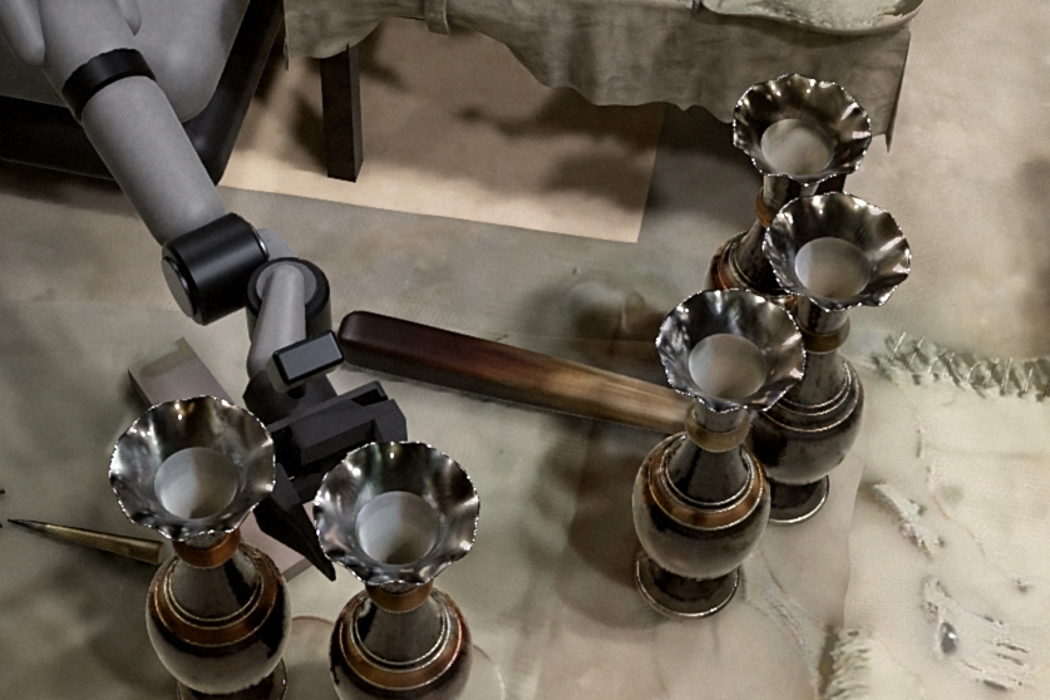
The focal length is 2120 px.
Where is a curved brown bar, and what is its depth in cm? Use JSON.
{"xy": [395, 351], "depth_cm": 166.2}
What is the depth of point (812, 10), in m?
1.530
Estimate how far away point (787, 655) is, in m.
1.564
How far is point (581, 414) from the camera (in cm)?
166.7
